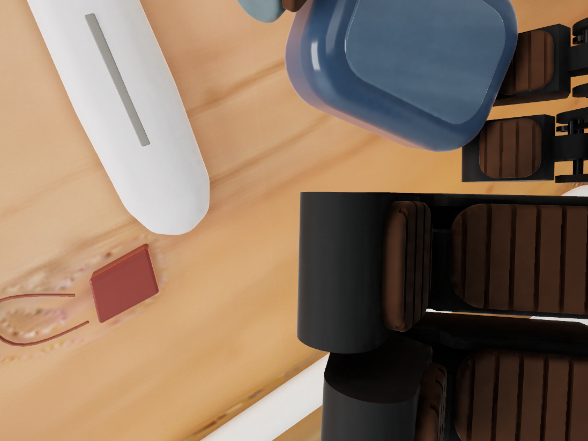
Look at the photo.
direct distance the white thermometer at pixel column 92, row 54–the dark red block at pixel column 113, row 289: 8.8 cm
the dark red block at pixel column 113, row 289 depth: 14.6 cm
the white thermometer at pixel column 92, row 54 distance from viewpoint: 11.5 cm
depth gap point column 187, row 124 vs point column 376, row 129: 3.0 cm
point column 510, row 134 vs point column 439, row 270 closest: point column 439, row 270
